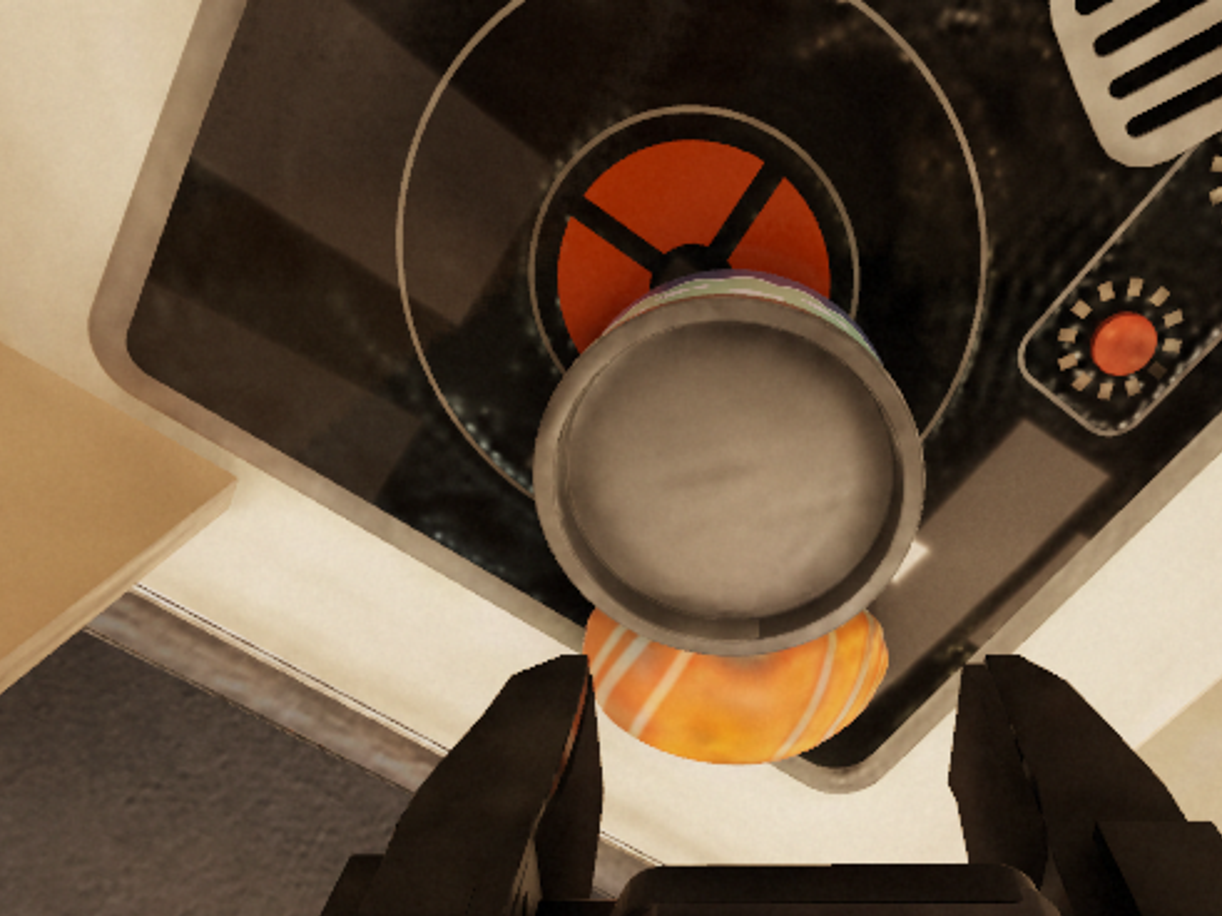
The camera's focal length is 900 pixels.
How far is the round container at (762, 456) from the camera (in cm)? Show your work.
Actual span ≈ 6.5 cm
Edge pixels: (599, 338), (868, 607)
Apparent span = √((868 - 599)² + (607 - 338)²) = 380 px
Depth = focal length × actual span / apparent span = 900 × 6.5 / 380 = 15.4 cm
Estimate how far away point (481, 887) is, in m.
0.086
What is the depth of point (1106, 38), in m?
0.146
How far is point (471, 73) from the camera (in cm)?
15.1
